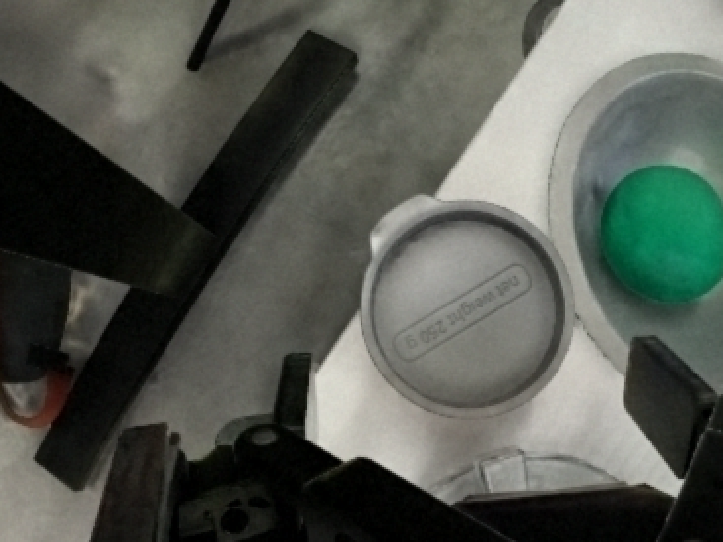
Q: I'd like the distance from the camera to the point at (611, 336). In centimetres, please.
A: 23.4 centimetres.
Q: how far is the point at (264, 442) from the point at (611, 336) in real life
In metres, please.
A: 0.173 metres.
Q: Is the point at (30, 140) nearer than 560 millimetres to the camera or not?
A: Yes.
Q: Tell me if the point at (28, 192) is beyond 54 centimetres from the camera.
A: No.
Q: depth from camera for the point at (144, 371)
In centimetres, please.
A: 64.7 centimetres.
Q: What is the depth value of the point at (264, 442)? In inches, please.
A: 4.3 inches.
